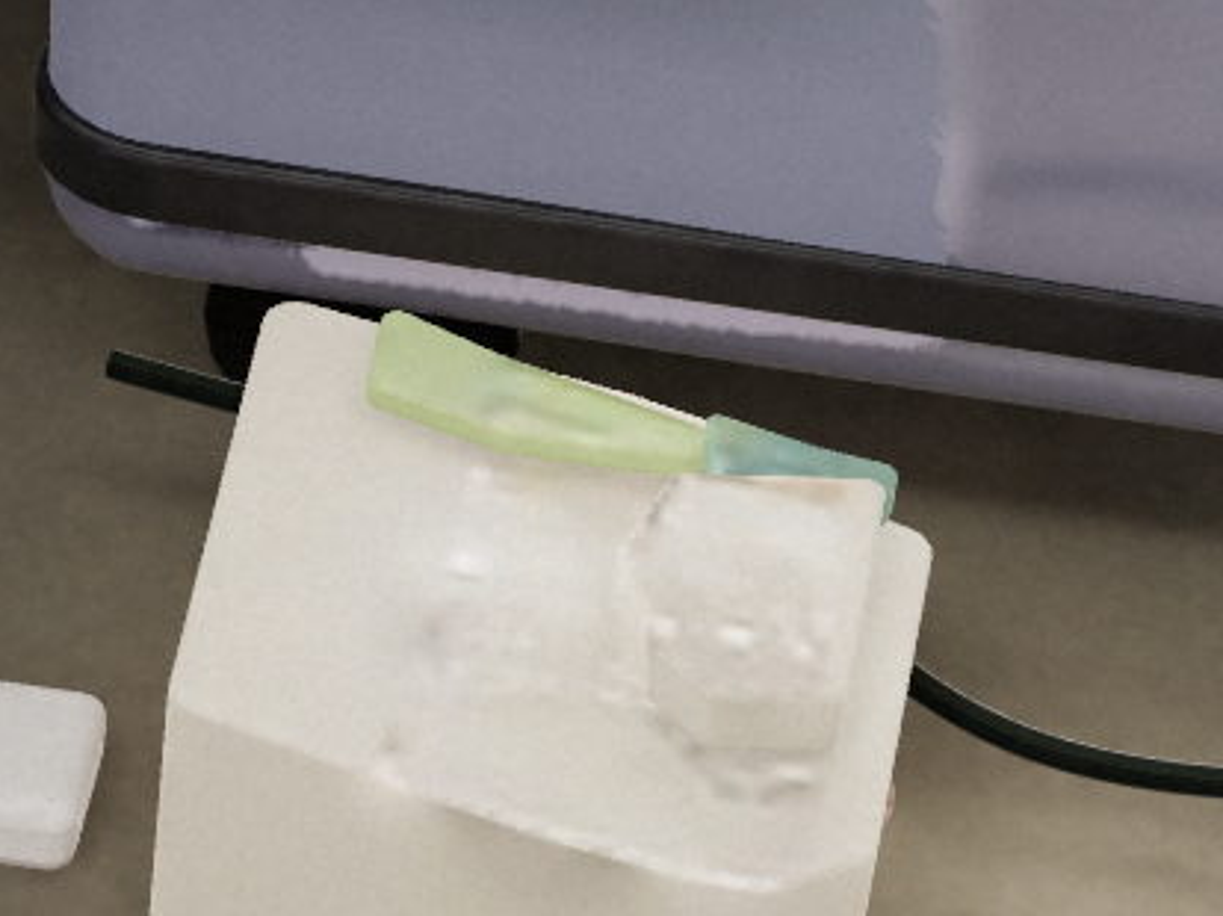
Prompt: Does the whitish container fit in 0.06 m of space side to side? Write 1 for yes and 0 for no.
Response: 0

